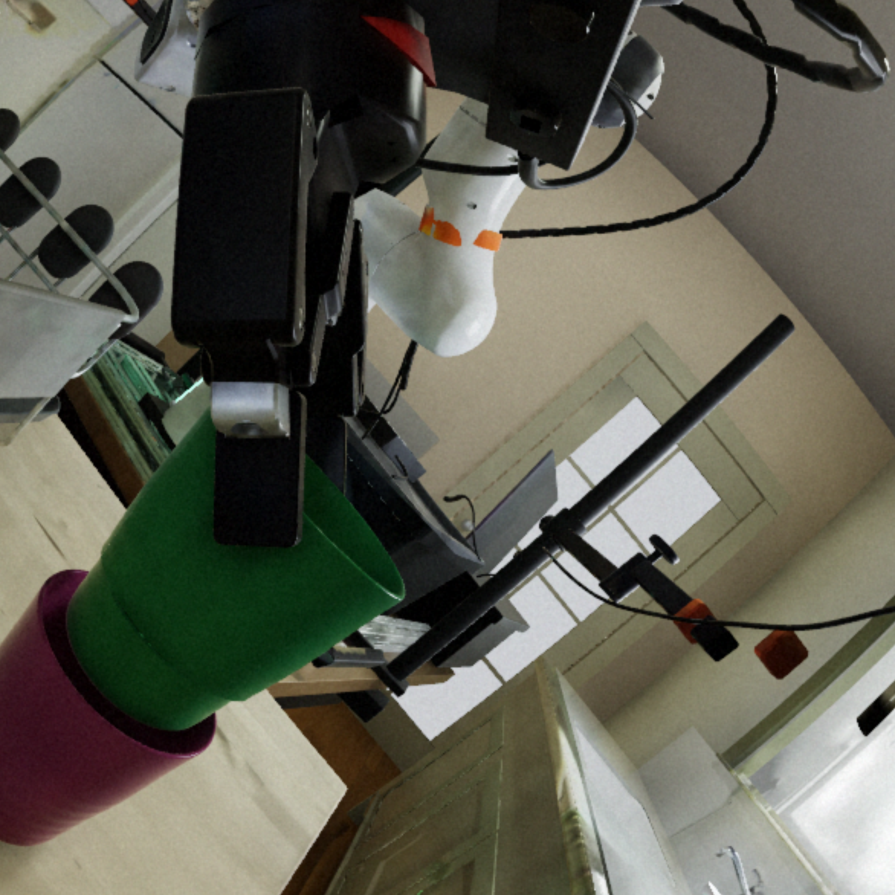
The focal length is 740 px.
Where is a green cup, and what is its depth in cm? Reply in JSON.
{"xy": [211, 605], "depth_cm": 18.9}
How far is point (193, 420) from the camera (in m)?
0.820
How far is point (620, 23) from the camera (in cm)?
15.7
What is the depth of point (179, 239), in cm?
14.3
